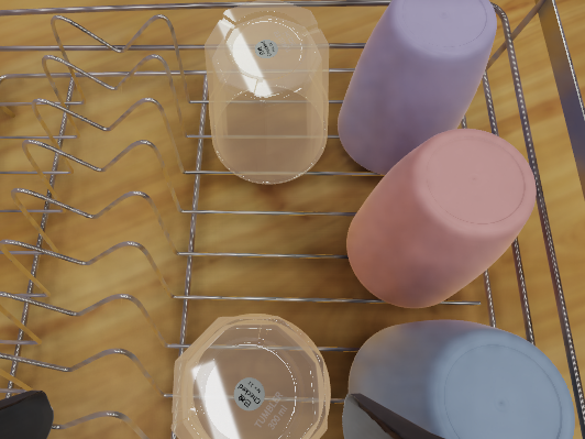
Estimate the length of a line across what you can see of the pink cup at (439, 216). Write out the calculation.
Actual span ≈ 6.4 cm
Opposite edges: (391, 168), (489, 266)
Apparent span = √((489 - 391)² + (266 - 168)²) = 139 px
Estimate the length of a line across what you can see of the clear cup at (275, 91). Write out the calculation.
Actual span ≈ 7.2 cm
Opposite edges: (208, 91), (328, 91)
Apparent span = 328 - 208 = 120 px
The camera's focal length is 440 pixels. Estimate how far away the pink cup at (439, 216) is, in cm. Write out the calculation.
Distance from the camera = focal length × actual span / apparent span = 440 × 6.4 / 139 = 20.3 cm
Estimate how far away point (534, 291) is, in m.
0.303
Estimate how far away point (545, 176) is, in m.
0.331
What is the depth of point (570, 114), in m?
0.229
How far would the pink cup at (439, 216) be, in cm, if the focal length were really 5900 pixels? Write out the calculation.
Distance from the camera = focal length × actual span / apparent span = 5900 × 6.4 / 139 = 271.7 cm
